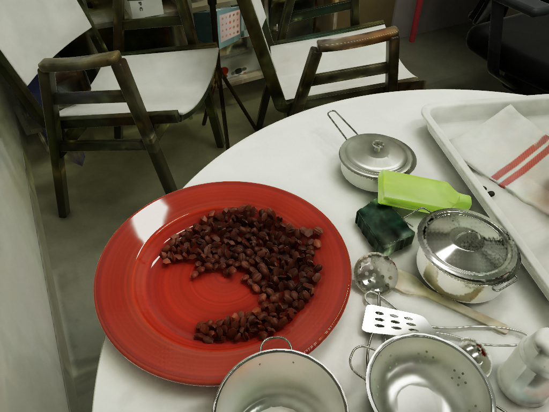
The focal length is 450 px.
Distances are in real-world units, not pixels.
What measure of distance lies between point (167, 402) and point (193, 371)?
36mm

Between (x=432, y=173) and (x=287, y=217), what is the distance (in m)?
0.22

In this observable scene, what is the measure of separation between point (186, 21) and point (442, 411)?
1452 mm

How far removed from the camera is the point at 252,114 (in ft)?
6.76

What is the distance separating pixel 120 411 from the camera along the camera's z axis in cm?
37.9

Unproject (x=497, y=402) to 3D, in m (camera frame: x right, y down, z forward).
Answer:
(0.191, 0.167, 0.385)

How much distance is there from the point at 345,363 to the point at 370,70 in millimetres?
1056

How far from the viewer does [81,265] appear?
141.8 cm

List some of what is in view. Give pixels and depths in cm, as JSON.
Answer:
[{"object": "wire-handled utensil", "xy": [369, 316], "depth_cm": 43.5}, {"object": "steel pot", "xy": [450, 291], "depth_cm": 44.9}, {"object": "steel pan", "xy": [360, 183], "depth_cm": 57.4}, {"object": "chair", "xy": [157, 80], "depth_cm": 148.4}, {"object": "small metal container", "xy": [435, 375], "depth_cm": 39.0}]

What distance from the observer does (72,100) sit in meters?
1.21

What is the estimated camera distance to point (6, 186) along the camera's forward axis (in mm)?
1174

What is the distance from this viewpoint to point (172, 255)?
0.49 metres

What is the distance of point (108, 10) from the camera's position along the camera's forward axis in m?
1.72

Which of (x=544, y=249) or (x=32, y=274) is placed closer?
(x=544, y=249)

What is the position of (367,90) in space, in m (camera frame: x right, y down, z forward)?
(0.284, -0.353, 1.376)

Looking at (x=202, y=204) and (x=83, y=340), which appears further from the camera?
(x=83, y=340)

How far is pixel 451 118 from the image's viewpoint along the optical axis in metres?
0.69

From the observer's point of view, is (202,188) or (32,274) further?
(32,274)
